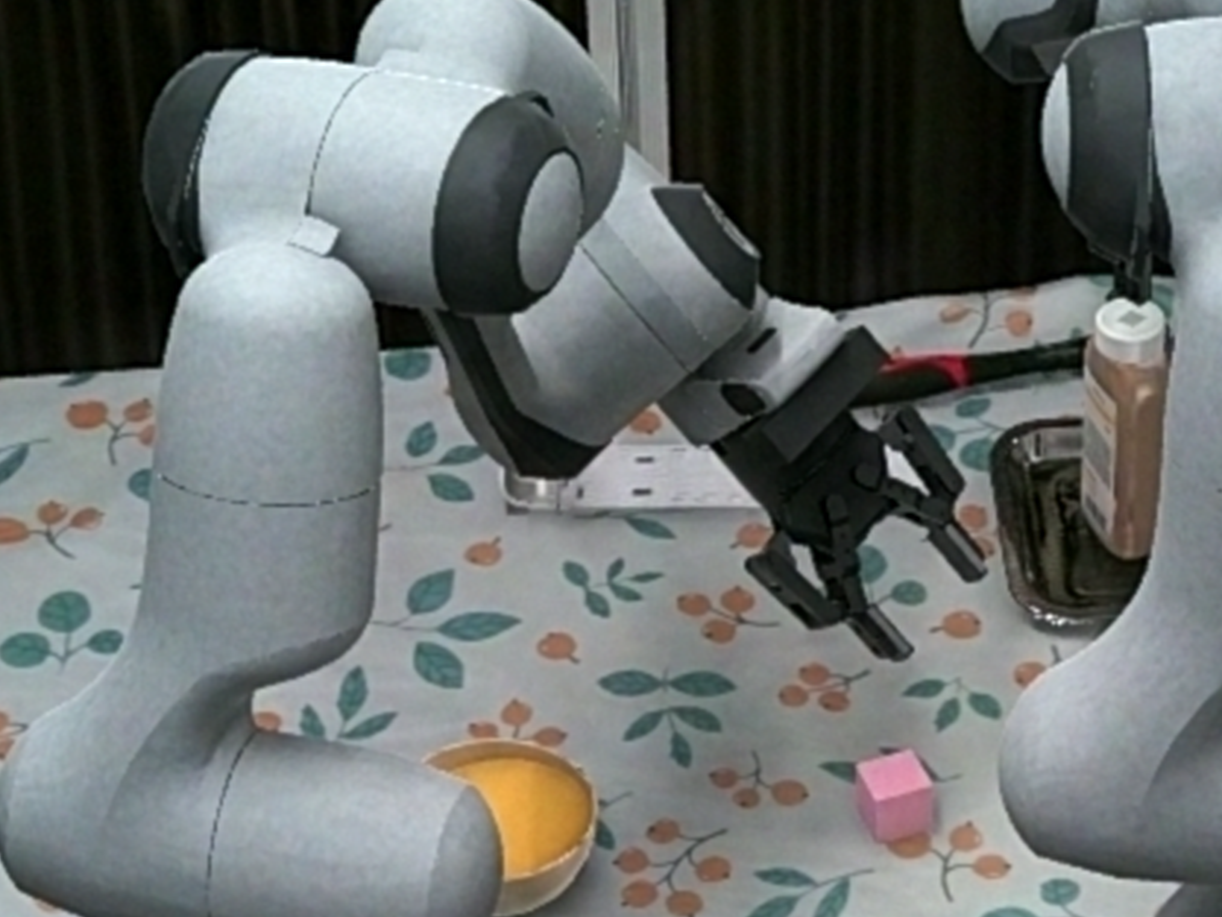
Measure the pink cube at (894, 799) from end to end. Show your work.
Physical size ≈ 4.9 cm
Endpoints: (882, 756), (905, 837)
Apparent size = √((905 − 882)² + (837 − 756)²) = 84 px
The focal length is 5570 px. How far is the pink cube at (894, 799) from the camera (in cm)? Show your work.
Depth = focal length × physical size / apparent size = 5570 × 4.9 / 84 = 324.9 cm
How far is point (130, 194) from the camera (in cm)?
361.2
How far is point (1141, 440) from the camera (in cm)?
332.3
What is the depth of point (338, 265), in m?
2.631
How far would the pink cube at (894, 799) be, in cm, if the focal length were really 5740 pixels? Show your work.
Depth = focal length × physical size / apparent size = 5740 × 4.9 / 84 = 334.8 cm
